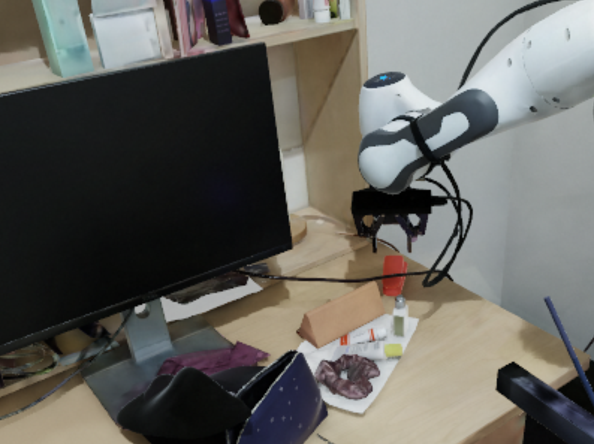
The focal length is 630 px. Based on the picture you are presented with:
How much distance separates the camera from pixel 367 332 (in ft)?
3.614

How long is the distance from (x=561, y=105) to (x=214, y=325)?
739 millimetres

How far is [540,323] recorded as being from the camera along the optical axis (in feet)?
6.962

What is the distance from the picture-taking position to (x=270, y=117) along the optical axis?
1007 mm

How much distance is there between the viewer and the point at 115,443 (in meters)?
0.943

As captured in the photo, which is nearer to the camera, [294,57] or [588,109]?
[294,57]

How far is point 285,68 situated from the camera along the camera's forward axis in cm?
145.8

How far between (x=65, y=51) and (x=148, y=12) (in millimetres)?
145

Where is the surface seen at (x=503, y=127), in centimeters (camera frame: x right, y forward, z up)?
(26.2, 80.1, 11.9)

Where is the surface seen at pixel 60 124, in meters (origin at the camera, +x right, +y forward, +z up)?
(-0.313, 0.851, 0.127)

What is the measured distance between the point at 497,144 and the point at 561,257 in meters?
0.416

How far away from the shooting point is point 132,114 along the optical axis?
895 mm

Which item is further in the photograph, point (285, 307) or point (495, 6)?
point (495, 6)

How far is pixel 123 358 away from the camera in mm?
1124

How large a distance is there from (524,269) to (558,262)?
0.498ft

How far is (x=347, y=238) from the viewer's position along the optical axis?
4.737ft

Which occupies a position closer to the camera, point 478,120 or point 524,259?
point 478,120
